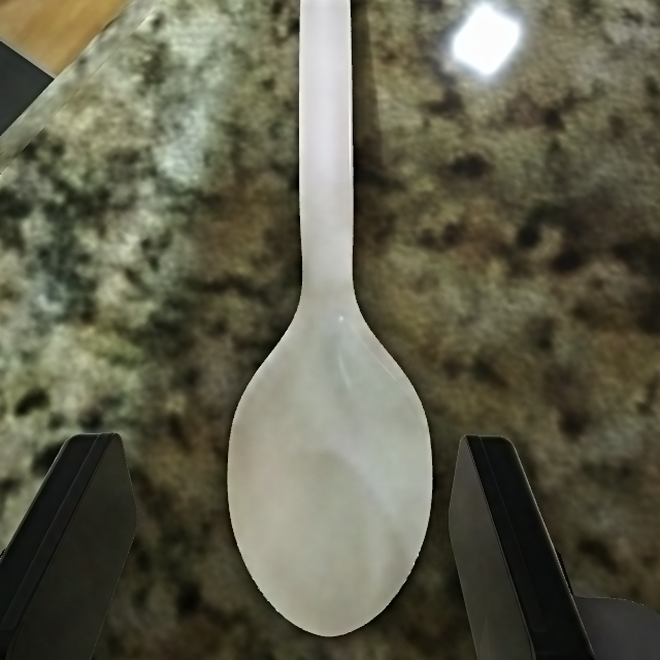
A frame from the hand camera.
Along the viewing direction, how far away is the white plastic spoon at pixel x=317, y=504? Report lengths in inches. Leave out the unit.
=> 4.1
How far back from the lens is the point at x=627, y=166? Report lengths in inches. Leave out the unit.
=> 4.9
Can you tell how far the point at x=185, y=565 is from the camera? Report lengths in inches. Leave out the unit.
=> 4.2
What's the range from the camera to the point at x=466, y=67? Report lengths in inches. Leave out the unit.
=> 5.1
